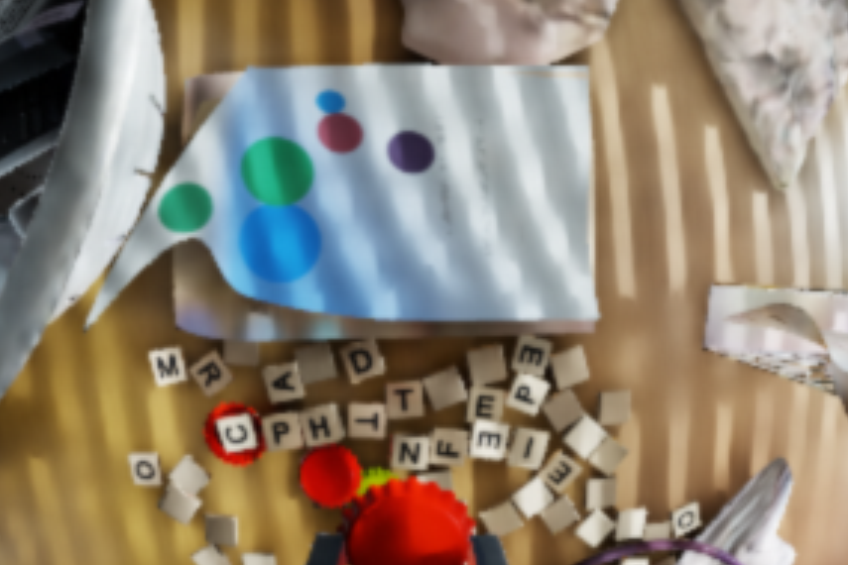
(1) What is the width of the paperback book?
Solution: around 12.8 centimetres
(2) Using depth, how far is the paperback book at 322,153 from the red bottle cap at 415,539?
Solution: around 17.7 centimetres
